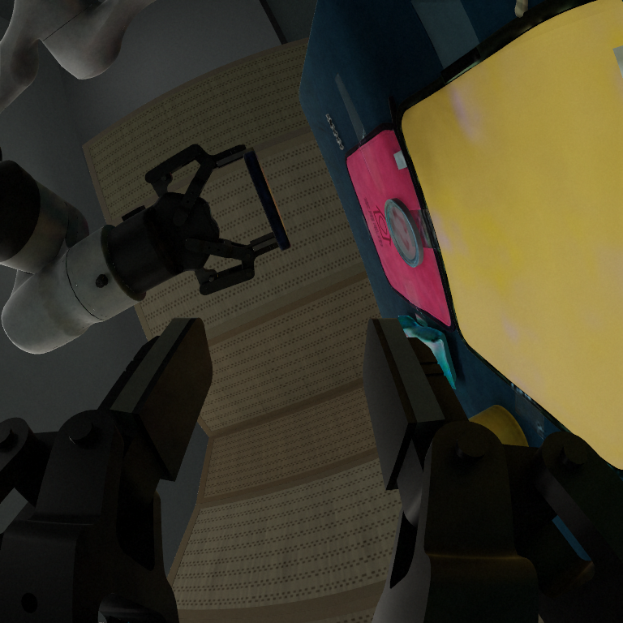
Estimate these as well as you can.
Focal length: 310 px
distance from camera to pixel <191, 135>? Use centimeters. 118.5
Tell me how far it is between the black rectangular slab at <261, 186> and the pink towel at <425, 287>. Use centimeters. 31.3
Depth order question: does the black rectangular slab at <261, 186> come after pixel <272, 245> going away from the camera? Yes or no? no
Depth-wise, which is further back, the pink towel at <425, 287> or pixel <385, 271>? pixel <385, 271>
